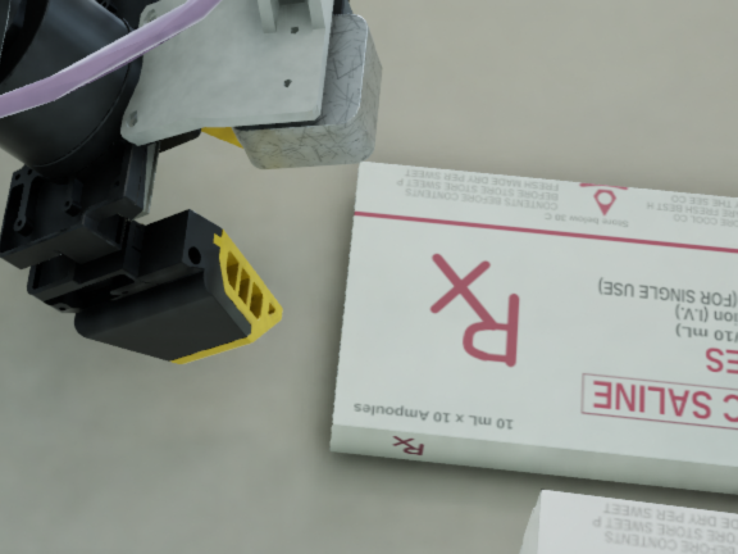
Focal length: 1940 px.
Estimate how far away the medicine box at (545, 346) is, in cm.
75.9
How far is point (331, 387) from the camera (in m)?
0.721
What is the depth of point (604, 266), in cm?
71.9
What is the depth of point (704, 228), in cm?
72.7
